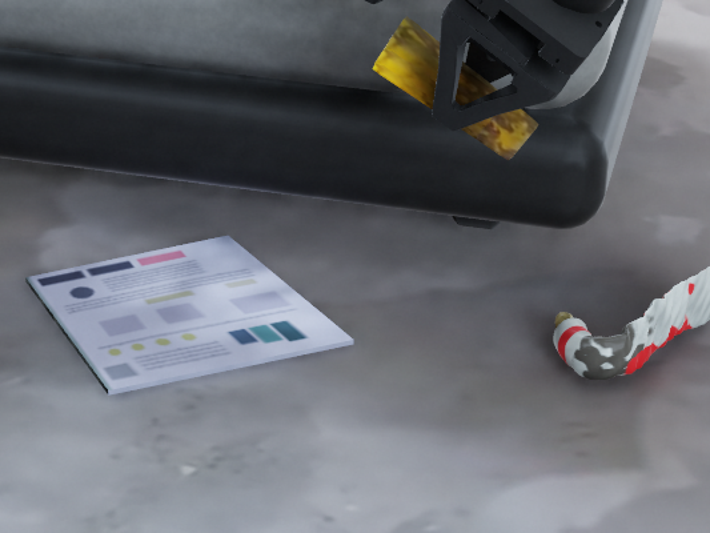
the surface at x=3, y=76 range from camera - 1252 millimeters
nearer the camera, the surface at x=55, y=252 or the surface at x=211, y=499 - the surface at x=211, y=499
the printed card near x=156, y=312 z distance from camera - 1192 millimeters
